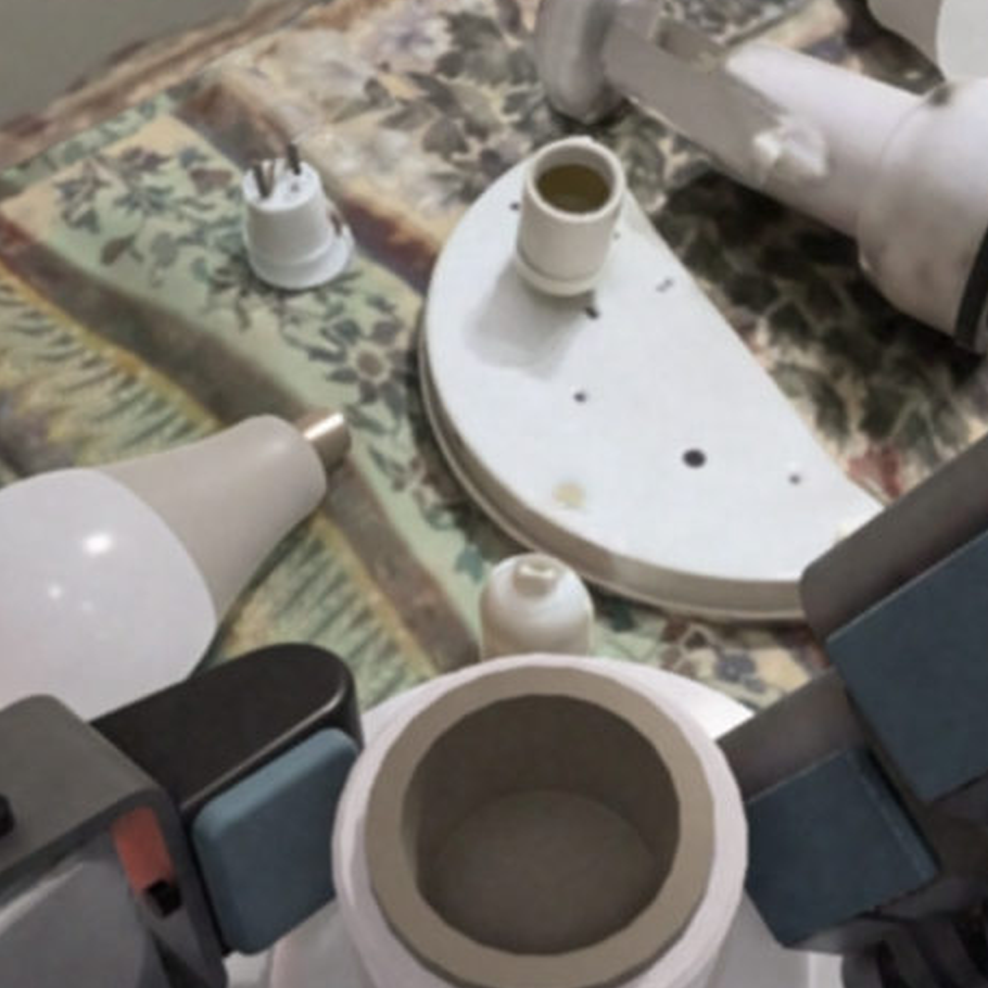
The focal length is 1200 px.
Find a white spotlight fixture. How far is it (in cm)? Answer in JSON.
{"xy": [913, 168], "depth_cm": 47.5}
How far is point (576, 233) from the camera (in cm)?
46.3
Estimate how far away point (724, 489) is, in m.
0.463
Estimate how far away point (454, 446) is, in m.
0.487
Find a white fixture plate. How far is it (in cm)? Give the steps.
Position in the image: (606, 383)
Opposite edges: (488, 521), (735, 333)
Span in the image = √((735 - 488)² + (521 - 333)²) = 310 px
Physical span ≈ 13.1 cm
Depth = focal length · physical span / span in the image = 1200 · 13.1 / 310 = 50.7 cm
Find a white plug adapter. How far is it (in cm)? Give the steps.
Position in the image: (292, 203)
Opposite edges: (254, 158), (317, 284)
Span in the image = √((317 - 254)² + (284 - 158)²) = 141 px
Physical span ≈ 5.9 cm
Depth = focal length · physical span / span in the image = 1200 · 5.9 / 141 = 50.2 cm
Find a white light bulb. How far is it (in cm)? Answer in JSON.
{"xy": [146, 559], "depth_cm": 38.0}
